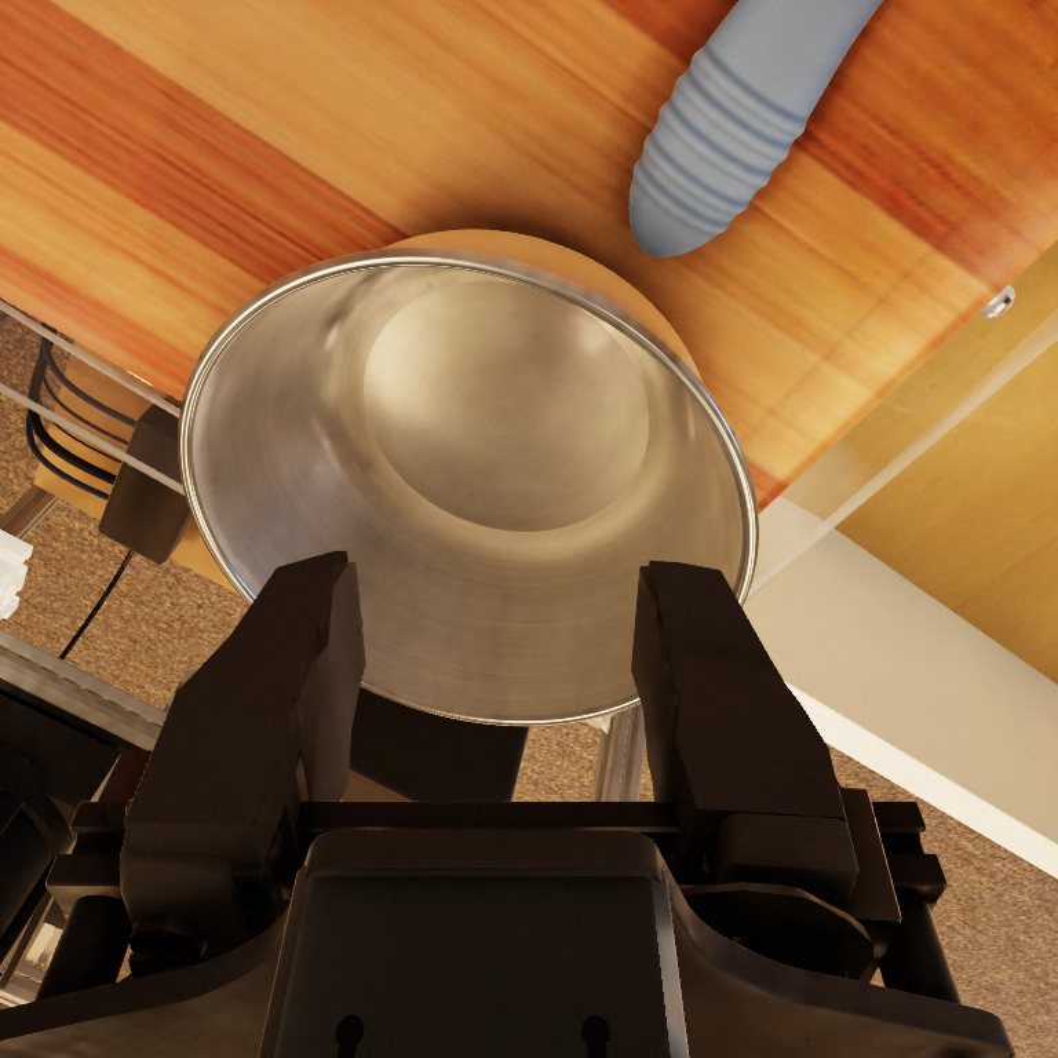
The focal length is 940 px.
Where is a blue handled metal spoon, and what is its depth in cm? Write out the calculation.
Pixel: (707, 121)
Edges: (680, 75), (792, 143)
Span in the image = √((792 - 680)² + (143 - 75)²) = 131 px
Physical span ≈ 2.3 cm
Depth = focal length · physical span / span in the image = 940 · 2.3 / 131 = 16.5 cm
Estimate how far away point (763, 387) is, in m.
0.204
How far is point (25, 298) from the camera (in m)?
0.227
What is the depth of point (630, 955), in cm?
6.4
